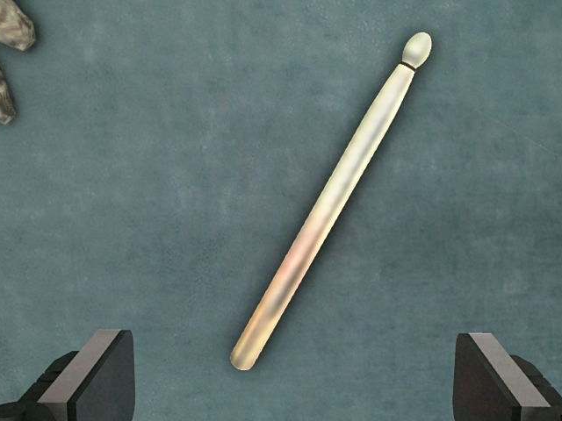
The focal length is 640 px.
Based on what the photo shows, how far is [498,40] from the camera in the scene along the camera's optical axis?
1.282 feet

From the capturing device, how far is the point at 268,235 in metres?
0.417

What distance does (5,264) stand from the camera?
0.428 m

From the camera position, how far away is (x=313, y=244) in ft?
1.313

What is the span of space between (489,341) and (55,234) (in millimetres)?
345

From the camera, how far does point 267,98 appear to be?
0.403 m

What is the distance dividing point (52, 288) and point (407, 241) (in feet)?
0.772

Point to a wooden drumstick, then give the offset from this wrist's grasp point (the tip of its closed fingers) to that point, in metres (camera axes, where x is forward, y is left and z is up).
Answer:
[259,322], offset (0.261, 0.017, -0.035)

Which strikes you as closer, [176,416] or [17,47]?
[17,47]

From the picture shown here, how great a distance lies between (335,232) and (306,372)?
97 mm

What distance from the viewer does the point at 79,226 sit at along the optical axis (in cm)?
42.1

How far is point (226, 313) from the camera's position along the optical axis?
0.426 m

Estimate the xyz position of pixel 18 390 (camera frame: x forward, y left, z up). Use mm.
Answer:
(442, 178, -123)

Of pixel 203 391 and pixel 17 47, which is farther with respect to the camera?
pixel 203 391

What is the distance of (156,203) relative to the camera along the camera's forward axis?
1.367 feet

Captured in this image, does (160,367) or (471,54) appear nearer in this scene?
(471,54)

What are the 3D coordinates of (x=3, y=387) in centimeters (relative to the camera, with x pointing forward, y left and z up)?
(44.2, 18.8, -12.0)

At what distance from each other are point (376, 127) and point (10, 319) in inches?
10.69
